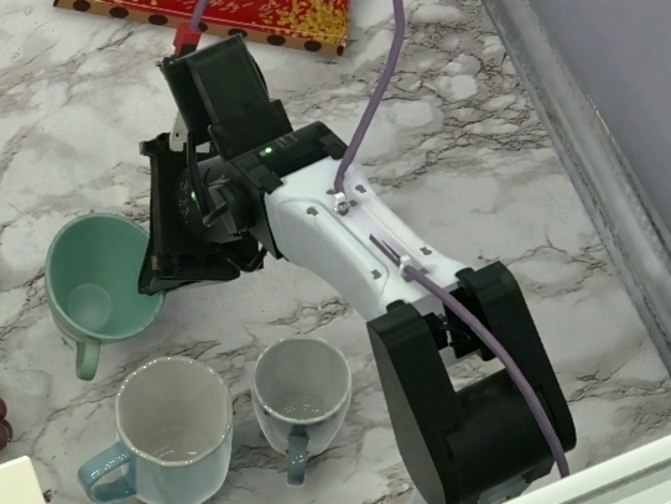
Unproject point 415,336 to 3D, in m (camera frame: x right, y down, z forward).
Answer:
(0.046, 0.049, 2.045)

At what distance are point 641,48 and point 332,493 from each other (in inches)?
15.61

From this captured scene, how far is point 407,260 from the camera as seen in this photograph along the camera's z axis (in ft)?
6.836

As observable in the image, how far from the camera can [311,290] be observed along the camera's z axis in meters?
2.576

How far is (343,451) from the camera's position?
2.518m

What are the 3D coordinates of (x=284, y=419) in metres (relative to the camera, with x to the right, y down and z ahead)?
(-0.036, 0.116, 2.432)

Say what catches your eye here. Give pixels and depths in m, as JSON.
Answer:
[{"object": "grey blue mug", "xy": [307, 365], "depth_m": 2.496}, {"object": "light blue mug", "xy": [180, 400], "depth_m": 2.472}, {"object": "green mug", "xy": [93, 282], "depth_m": 2.499}]

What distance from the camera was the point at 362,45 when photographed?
8.774ft

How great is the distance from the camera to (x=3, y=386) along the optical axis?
253.2cm

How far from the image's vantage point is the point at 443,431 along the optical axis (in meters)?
2.058

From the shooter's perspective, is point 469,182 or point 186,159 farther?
point 469,182

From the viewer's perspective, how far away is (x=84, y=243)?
2476 mm

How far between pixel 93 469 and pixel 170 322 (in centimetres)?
19.6

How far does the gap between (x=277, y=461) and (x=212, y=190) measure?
0.327 meters

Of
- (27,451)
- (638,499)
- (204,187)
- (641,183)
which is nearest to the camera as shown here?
(638,499)

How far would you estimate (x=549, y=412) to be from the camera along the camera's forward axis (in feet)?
6.795

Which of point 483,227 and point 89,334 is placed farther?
point 483,227

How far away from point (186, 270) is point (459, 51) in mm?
385
